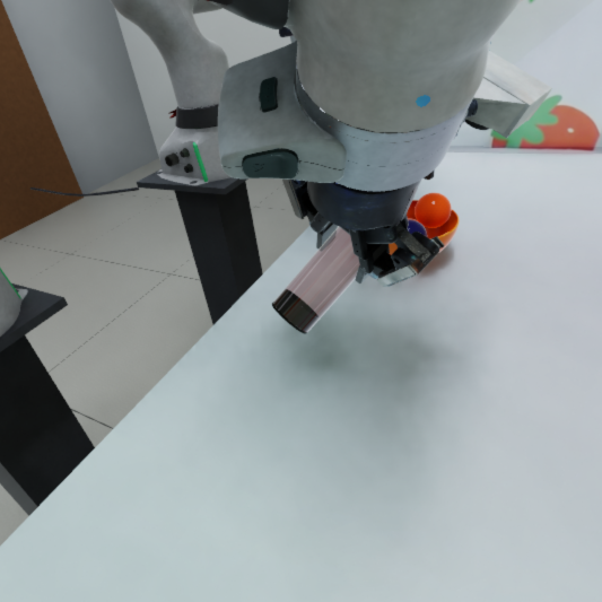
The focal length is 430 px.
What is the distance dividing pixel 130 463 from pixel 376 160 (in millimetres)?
299

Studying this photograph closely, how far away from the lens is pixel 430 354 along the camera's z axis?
1.348 feet

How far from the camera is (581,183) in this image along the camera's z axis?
2.213 ft

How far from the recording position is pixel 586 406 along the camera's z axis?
1.140 feet

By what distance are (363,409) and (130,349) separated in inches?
56.72

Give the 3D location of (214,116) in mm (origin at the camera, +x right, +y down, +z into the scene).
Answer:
(-160, -337, 772)

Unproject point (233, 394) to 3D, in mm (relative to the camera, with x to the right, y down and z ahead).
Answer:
(-63, 87, 394)

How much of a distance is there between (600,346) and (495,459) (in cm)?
16.7

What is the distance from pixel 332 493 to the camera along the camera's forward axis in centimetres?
30.8

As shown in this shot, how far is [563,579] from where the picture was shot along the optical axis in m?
0.254

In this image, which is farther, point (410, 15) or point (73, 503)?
point (73, 503)

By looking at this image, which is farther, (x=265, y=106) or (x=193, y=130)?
(x=193, y=130)

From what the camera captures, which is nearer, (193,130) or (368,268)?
(368,268)

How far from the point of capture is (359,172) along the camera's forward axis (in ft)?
0.720

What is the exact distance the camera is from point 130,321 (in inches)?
69.60

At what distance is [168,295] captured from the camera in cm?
190.1
